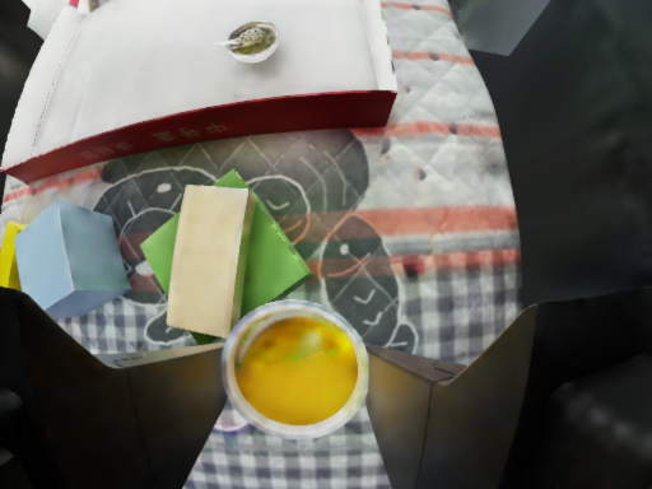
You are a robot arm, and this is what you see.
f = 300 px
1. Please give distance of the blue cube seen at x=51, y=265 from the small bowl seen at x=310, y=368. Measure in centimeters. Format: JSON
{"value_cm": 16.9}
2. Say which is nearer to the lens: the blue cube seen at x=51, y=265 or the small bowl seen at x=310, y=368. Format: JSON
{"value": "small bowl"}
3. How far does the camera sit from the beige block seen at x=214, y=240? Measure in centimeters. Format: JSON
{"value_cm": 11.6}
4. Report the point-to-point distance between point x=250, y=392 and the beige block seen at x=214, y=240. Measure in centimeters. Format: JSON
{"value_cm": 6.2}
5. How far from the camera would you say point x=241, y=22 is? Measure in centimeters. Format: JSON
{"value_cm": 20.7}
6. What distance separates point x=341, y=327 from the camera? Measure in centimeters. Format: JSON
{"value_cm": 7.8}
